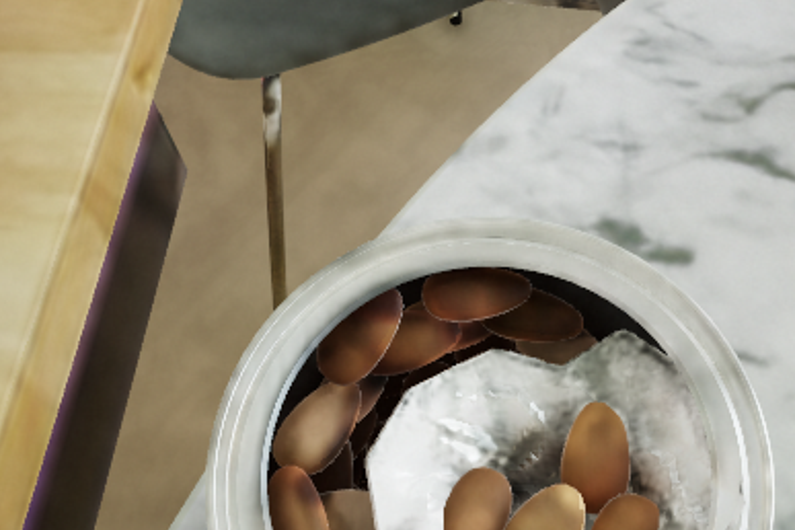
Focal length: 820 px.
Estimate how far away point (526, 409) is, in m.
0.145
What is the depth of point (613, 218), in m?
0.216
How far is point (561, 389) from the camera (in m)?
0.145
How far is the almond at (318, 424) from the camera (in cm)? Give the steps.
Real size ≈ 1.1 cm
Edges: (298, 404), (342, 449)
Size in the image = √((342 - 298)² + (449 - 404)²) = 63 px
Depth = focal length × real size / size in the image = 820 × 1.1 / 63 = 14.3 cm
